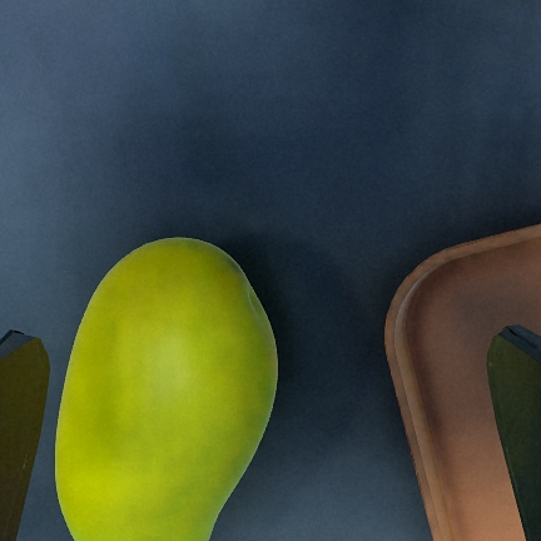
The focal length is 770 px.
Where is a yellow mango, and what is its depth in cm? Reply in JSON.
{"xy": [163, 450], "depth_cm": 21.2}
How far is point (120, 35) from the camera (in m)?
0.240
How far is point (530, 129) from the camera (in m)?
0.227
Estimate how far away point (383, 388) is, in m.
0.254
